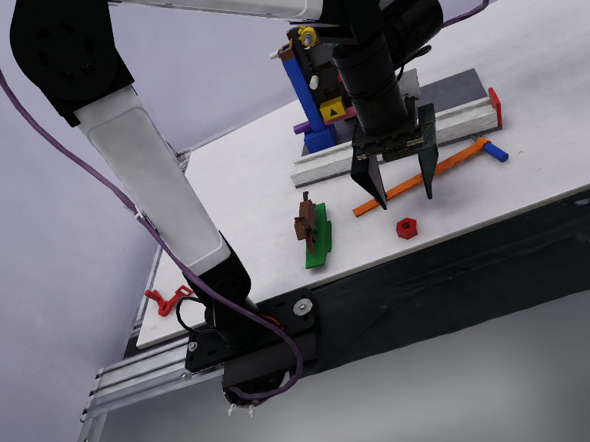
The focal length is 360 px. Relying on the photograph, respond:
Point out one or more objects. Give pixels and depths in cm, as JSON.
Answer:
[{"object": "blue post", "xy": [314, 120], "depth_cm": 76.2}, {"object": "red bracket", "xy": [163, 305], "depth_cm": 64.0}, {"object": "orange bar", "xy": [471, 152], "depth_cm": 58.1}]

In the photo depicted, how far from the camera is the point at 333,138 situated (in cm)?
78.4

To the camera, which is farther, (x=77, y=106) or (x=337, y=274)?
(x=337, y=274)

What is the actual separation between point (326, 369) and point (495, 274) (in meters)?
0.23

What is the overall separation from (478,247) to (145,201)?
0.40 m

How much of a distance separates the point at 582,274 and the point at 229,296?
1.256 ft

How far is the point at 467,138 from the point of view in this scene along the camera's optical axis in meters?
0.62

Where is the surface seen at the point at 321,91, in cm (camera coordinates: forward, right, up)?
(72.7, 5.1, 24.8)

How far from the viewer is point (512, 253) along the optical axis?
0.43 metres

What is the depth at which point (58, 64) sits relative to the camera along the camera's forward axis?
262mm

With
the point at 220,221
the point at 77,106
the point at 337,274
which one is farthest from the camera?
the point at 220,221

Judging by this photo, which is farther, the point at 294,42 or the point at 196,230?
the point at 294,42

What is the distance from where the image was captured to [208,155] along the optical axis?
1083 mm

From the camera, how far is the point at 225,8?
319 millimetres

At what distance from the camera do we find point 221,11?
1.074ft

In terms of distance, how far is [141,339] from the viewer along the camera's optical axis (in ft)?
2.02

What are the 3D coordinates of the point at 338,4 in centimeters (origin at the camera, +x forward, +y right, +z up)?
(35.0, 4.0, 19.7)

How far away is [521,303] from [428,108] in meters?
0.26
